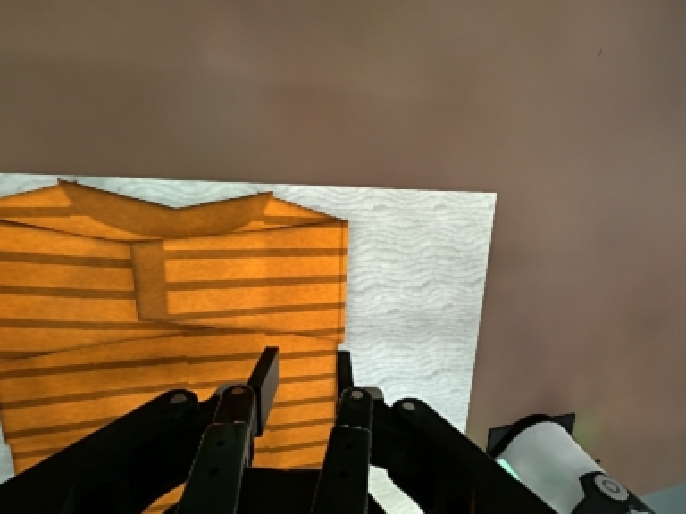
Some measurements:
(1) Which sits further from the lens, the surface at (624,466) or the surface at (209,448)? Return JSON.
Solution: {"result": "surface at (624,466)"}
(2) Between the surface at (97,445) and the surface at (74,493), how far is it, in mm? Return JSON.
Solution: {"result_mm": 11}
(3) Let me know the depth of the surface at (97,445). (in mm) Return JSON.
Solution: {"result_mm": 80}
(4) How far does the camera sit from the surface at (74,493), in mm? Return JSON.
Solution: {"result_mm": 71}
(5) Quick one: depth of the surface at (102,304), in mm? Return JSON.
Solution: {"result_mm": 237}
